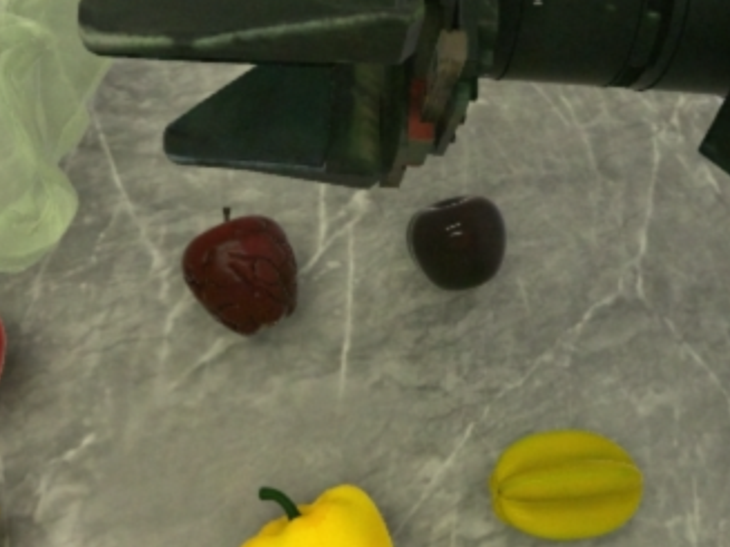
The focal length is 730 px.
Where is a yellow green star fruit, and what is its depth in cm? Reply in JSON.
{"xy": [568, 469], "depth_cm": 40.3}
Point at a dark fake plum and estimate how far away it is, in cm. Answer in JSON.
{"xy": [458, 233], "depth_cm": 45.4}
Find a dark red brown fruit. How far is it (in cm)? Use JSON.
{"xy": [255, 262], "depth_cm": 41.3}
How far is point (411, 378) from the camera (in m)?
0.46
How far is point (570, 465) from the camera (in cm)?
40.7
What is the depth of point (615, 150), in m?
0.62
